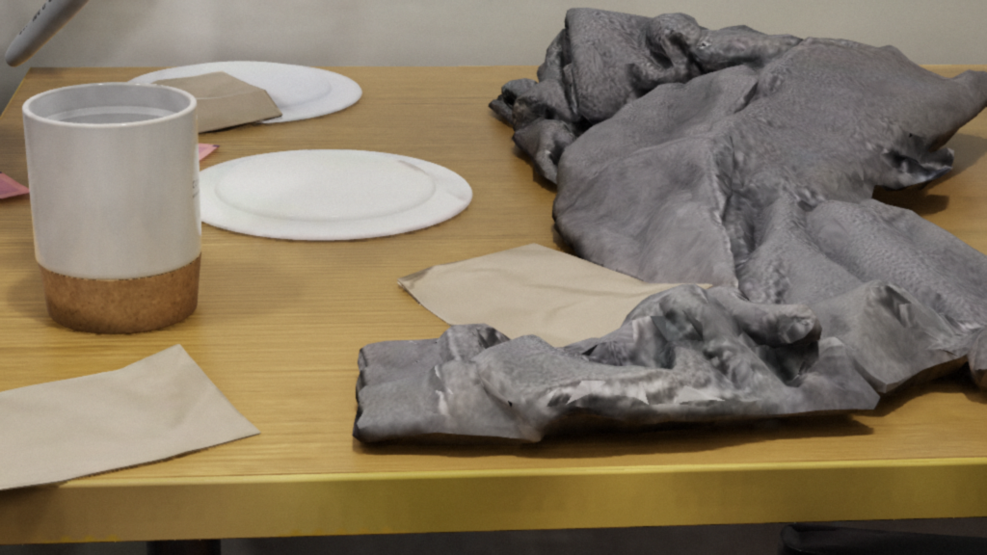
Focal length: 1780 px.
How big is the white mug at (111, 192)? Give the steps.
Physical size: about 14.1 cm
Opposite edges: (108, 82), (117, 334)
Apparent size = sqrt((117 - 108)^2 + (334 - 82)^2) = 252 px
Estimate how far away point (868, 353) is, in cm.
85.2
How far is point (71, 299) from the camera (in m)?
0.92
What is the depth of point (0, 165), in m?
1.20
